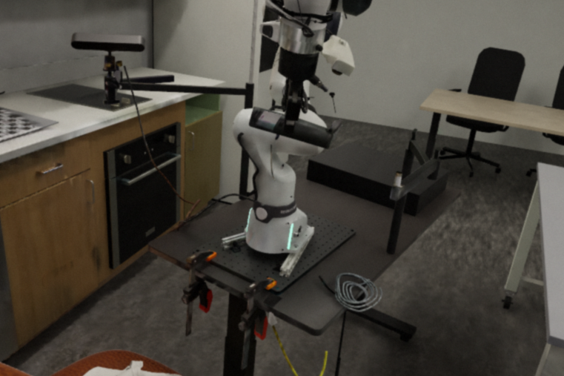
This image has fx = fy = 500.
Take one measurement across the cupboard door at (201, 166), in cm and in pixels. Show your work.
True span ≈ 58.4 cm
Endpoints: (200, 207), (204, 117)
Apparent span = √((204 - 200)² + (207 - 117)²) = 90 px
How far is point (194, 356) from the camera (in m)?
2.087
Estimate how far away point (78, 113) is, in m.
2.147
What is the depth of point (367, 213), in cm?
180.8
